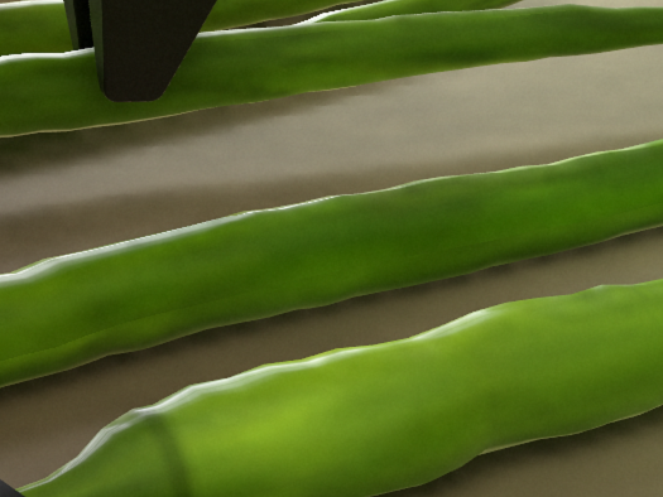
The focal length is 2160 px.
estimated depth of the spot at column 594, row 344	0.295 meters.
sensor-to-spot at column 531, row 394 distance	0.290 meters.
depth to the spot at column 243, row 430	0.270 meters.
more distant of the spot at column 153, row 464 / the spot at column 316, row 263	The spot at column 316, row 263.
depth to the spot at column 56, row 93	0.388 meters.
